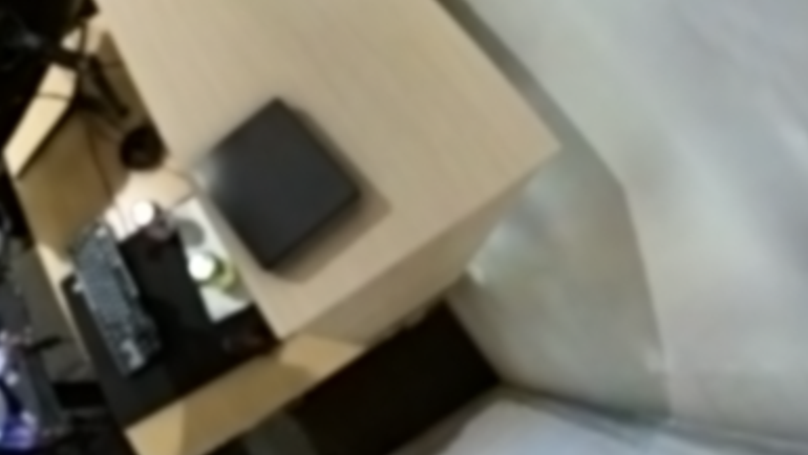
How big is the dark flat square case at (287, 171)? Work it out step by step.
Actual size ≈ 8.6 cm
Edges: (226, 222), (321, 144)
Size in the image = √((321 - 226)² + (222 - 144)²) = 123 px
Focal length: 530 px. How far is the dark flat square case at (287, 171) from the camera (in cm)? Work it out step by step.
Depth = focal length · actual size / size in the image = 530 · 8.6 / 123 = 37.1 cm
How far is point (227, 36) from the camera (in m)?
0.423
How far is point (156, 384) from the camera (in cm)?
109.2
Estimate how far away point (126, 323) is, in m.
1.095
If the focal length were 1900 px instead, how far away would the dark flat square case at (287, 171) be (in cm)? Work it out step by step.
Depth = focal length · actual size / size in the image = 1900 · 8.6 / 123 = 132.8 cm
